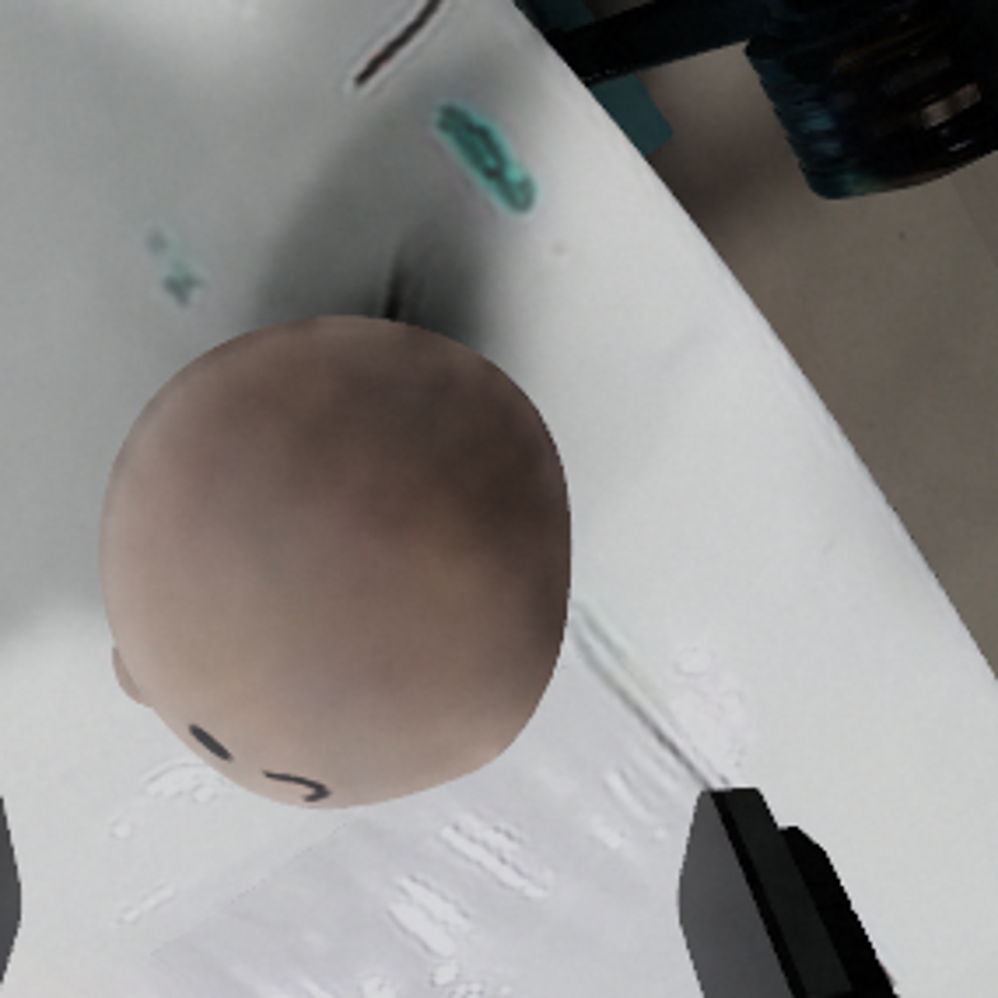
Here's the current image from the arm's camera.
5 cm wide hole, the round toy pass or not no
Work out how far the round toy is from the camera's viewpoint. 17.7 cm
